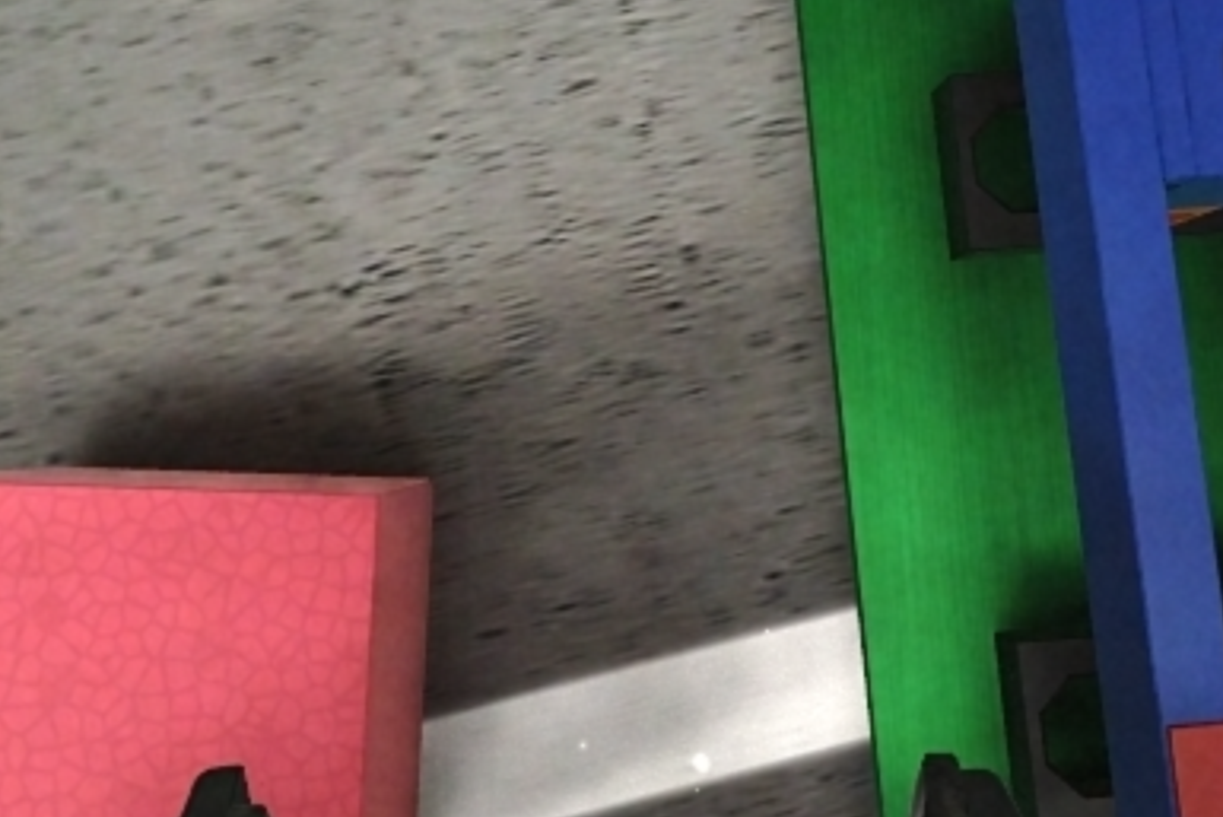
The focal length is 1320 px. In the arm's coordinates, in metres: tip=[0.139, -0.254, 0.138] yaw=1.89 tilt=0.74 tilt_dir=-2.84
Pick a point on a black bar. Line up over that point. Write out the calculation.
Black bar: at (970, 230)
Going straight down, the gripper lands at: (580, 645)
Gap right in the image ≈ 0.059 m
Gap up in the image ≈ 0.065 m
Image right, in the arm's axes = (cos(yaw), sin(yaw)) = (cos(1.89), sin(1.89)) = (-0.314, 0.949)
Image up, in the arm's axes = (-sin(yaw), cos(yaw)) = (-0.949, -0.314)
Move = gap right * image right + gap up * image up = 0.059 * (-0.314, 0.949) + 0.065 * (-0.949, -0.314) = (-0.080, 0.036) m
Target = tip + move = (0.139, -0.254) + (-0.080, 0.036) = (0.059, -0.218) m
Distance to move = sqrt((-0.080)^2 + 0.036^2) = 0.088 m
Lined up already (within 0.02 m)? 0.088 >= 0.02, so no
